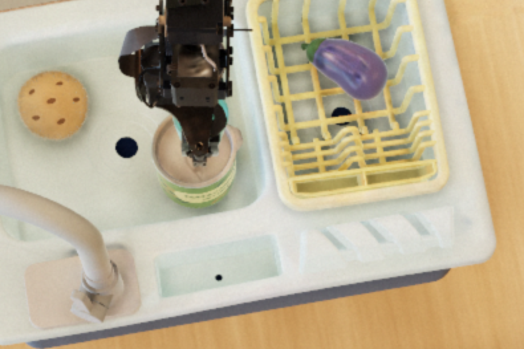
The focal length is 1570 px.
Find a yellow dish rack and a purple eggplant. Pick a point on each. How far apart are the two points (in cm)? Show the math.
Yellow dish rack: at (303, 198), depth ~ 119.5 cm
Purple eggplant: at (369, 81), depth ~ 122.0 cm
Difference in the image plane ~ 10.6 cm
Depth difference = 122.0 - 119.5 = 2.5 cm
Straight-line distance = sqrt(difference in the image plane**2 + depth difference**2) = sqrt(10.6**2 + 2.5**2) = 10.9 cm
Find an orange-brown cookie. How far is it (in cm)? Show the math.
Location: (40, 96)
Edges: (35, 74), (72, 136)
Span in pixels = sqrt((72 - 35)**2 + (136 - 74)**2) = 72 px
True span ~ 5.8 cm
Depth = focal length * true span / span in pixels = 1570 * 5.8 / 72 = 126.5 cm
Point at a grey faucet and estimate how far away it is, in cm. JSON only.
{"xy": [98, 279], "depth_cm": 109.9}
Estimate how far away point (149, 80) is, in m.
1.02
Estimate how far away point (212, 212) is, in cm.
124.7
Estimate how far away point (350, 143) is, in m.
1.25
